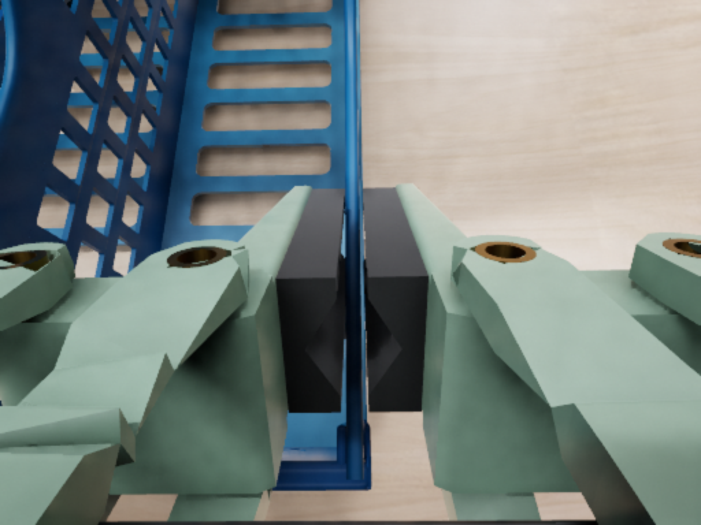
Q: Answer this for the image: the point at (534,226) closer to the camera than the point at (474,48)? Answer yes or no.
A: Yes
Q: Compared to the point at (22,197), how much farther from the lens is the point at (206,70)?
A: The gap is 10.5 centimetres.
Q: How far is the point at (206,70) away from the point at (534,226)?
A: That's roughly 17.1 centimetres.
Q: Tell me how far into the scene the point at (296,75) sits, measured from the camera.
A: It's about 21.4 centimetres away.
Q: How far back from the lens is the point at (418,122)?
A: 20.3 centimetres from the camera.
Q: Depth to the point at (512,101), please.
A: The camera is 20.6 centimetres from the point at (512,101).
